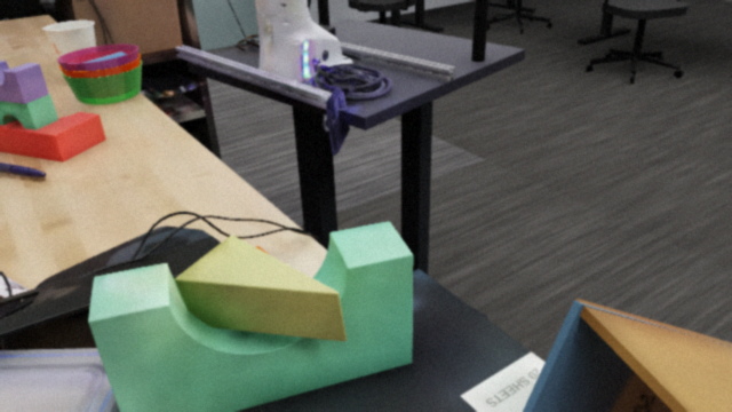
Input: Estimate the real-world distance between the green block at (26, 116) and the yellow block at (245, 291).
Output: 23 inches
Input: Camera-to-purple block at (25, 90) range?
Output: 27 inches
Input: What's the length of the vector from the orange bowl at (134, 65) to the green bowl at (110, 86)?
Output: 2 inches
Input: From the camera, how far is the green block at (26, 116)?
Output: 28 inches
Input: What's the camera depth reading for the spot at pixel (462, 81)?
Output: 49 inches
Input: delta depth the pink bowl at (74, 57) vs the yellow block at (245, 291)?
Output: 26 inches
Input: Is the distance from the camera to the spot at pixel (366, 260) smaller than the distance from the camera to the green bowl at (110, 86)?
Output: yes
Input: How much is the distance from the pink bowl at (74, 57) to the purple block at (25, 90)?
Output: 10 inches
